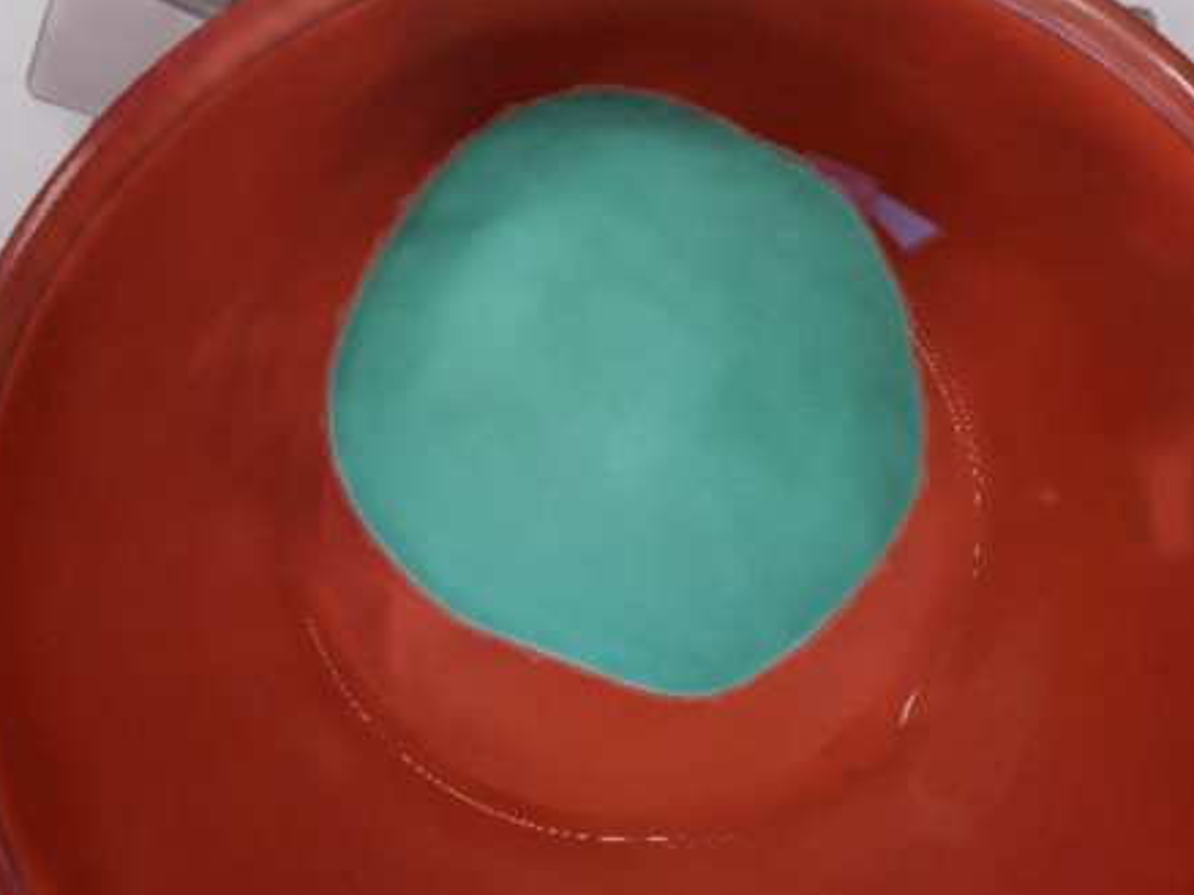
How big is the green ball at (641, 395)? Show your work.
Physical span ≈ 6.4 cm
Opposite edges: (368, 258), (907, 528)
Span in pixels = sqrt((907 - 368)^2 + (528 - 258)^2) = 603 px
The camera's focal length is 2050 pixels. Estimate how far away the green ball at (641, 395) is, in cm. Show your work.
Distance = focal length * physical span / span in pixels = 2050 * 6.4 / 603 = 21.8 cm
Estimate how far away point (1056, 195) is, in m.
0.23
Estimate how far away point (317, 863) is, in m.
0.27
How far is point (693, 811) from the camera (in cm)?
27.8
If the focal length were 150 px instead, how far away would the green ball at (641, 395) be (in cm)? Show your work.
Distance = focal length * physical span / span in pixels = 150 * 6.4 / 603 = 1.6 cm
